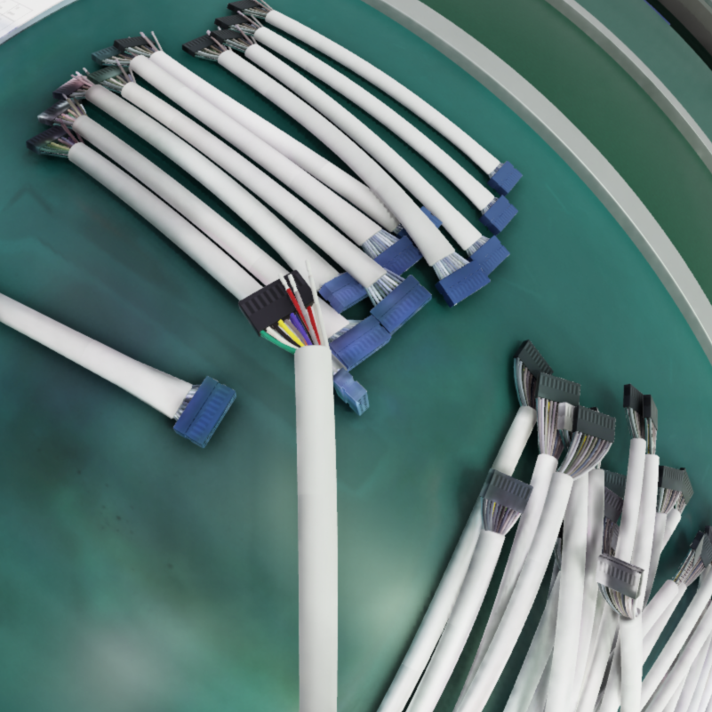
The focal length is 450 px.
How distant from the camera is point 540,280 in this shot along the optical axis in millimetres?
268

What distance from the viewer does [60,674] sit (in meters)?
0.134

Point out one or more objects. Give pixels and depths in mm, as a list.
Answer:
- white cable (318, 665): 114 mm
- harness (655, 705): 196 mm

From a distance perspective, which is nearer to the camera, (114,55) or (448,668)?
(448,668)

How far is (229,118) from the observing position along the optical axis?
0.735 ft

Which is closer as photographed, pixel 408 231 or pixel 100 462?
pixel 100 462

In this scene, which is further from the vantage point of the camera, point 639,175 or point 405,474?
point 639,175

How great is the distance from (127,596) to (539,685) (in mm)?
215

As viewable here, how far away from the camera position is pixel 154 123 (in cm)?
20.9

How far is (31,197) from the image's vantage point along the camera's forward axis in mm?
191

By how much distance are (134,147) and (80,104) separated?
0.184 feet

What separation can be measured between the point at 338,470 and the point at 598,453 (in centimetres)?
13.5

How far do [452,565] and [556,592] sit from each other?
6.2cm

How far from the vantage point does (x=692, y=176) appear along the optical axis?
425mm

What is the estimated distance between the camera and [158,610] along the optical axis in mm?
159

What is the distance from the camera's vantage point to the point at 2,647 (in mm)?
128

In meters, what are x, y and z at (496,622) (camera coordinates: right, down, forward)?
(0.072, 0.125, 0.183)

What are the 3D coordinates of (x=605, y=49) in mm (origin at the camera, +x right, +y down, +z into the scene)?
(340, -428, 453)
